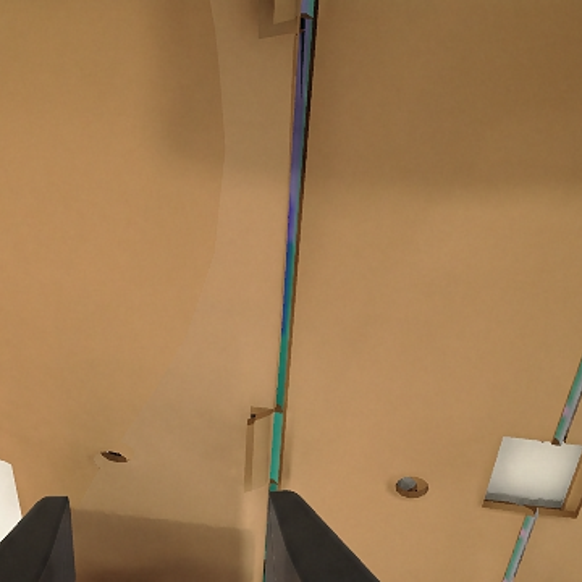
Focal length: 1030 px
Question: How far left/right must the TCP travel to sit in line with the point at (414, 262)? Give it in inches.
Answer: Right: 2.6in

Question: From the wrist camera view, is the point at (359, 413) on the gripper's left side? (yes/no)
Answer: No

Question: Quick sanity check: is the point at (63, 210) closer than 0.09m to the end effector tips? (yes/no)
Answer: No

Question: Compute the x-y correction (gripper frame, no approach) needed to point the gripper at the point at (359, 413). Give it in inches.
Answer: Right: 2.2in; down: 4.2in

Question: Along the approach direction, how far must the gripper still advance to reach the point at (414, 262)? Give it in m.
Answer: Approx. 0.156m

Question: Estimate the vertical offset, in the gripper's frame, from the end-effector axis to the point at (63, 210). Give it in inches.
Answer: Down: 1.3in

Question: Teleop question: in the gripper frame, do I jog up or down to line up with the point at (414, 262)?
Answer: Down

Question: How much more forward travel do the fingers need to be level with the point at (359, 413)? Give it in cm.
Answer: Approx. 17.4cm

